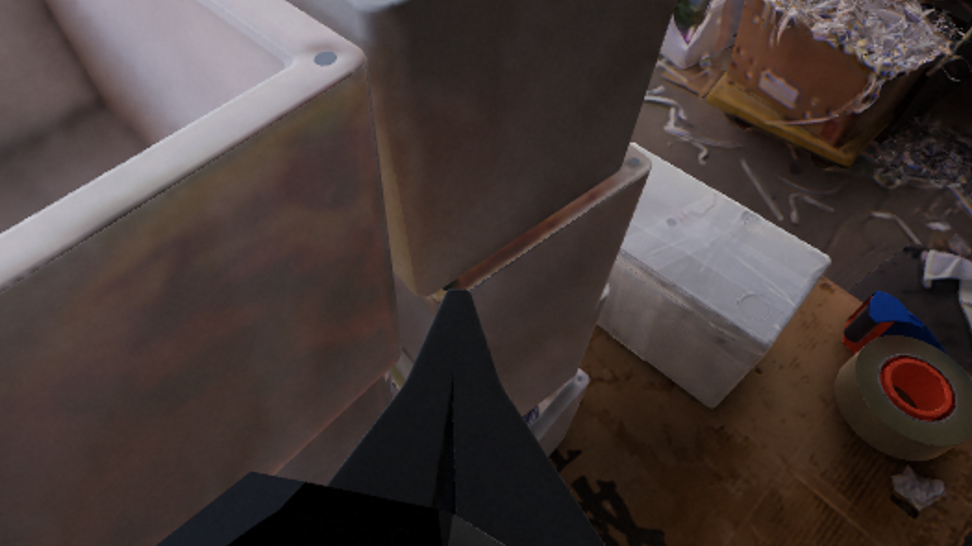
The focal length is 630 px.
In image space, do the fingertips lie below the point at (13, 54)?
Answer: yes
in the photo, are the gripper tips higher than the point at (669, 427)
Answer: yes
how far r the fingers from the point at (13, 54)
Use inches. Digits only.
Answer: 11.7
